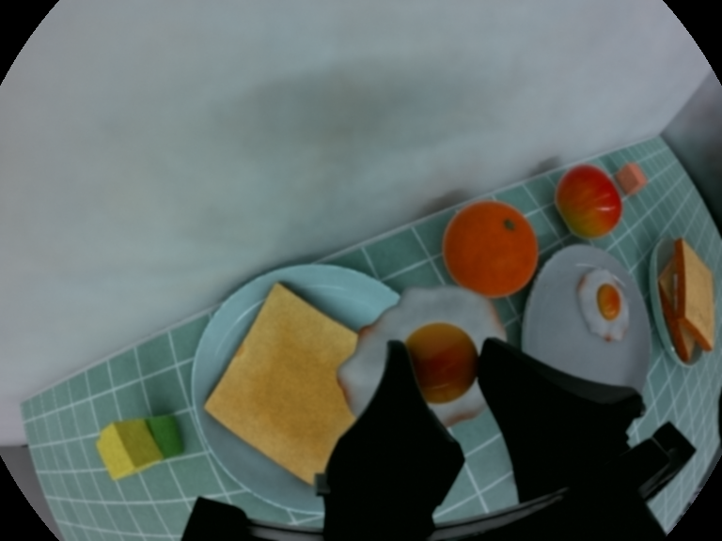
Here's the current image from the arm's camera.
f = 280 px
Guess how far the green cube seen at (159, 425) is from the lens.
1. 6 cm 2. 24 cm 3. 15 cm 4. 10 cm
3. 15 cm
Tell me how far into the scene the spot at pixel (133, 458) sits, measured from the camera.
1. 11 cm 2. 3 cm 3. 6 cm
1. 11 cm
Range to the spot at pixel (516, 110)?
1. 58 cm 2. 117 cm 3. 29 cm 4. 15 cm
4. 15 cm
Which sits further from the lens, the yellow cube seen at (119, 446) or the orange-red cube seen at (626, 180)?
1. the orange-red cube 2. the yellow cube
1. the orange-red cube
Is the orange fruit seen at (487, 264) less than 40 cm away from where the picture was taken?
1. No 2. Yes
2. Yes
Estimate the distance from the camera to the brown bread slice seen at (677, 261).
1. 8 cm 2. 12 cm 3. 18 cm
3. 18 cm
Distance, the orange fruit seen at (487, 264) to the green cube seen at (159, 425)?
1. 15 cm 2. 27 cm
2. 27 cm
